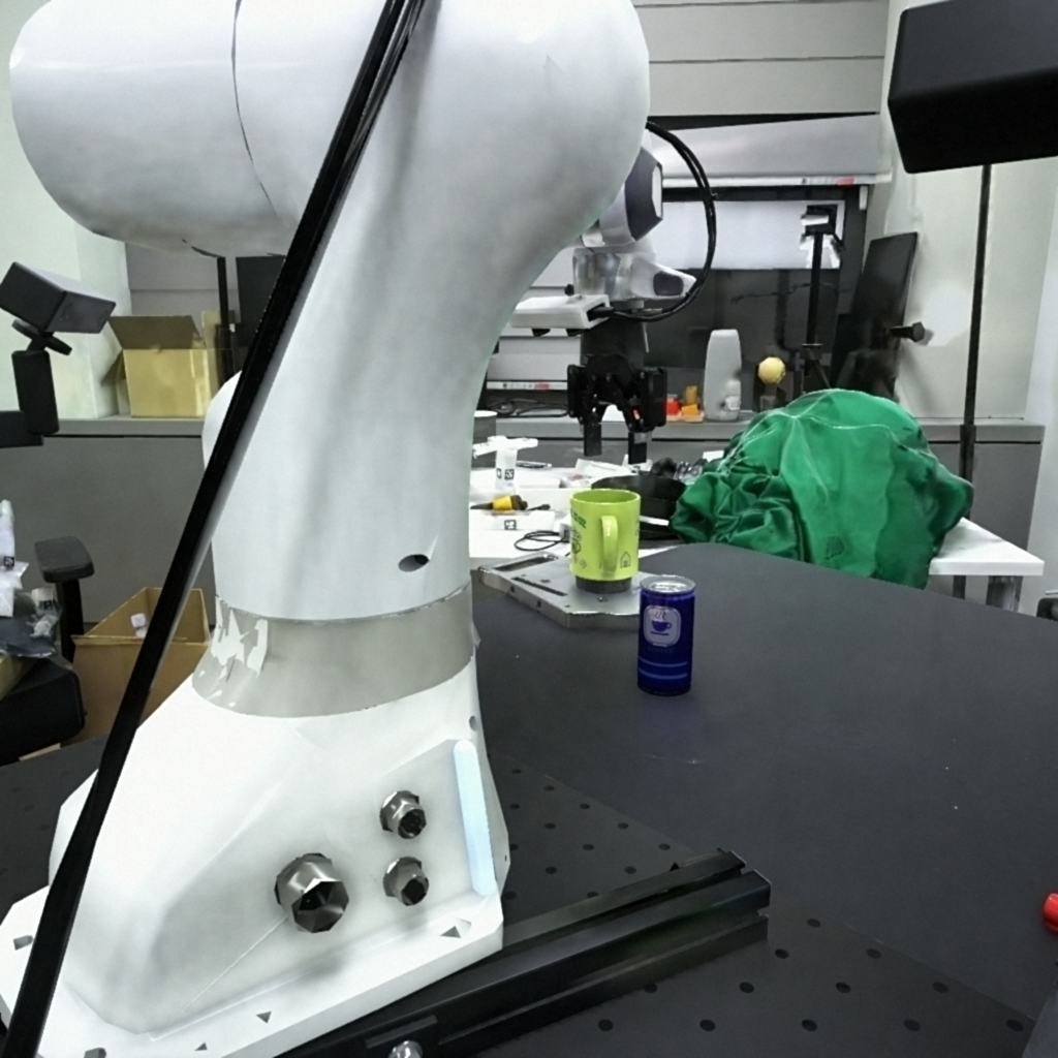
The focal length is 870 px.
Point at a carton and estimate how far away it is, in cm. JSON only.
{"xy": [183, 329], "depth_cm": 255.3}
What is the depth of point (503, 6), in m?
0.27
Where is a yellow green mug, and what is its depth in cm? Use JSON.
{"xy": [599, 551], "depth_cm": 103.8}
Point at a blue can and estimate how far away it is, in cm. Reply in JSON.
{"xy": [659, 616], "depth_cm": 80.8}
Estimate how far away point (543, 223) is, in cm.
30.3
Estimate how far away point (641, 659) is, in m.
0.83
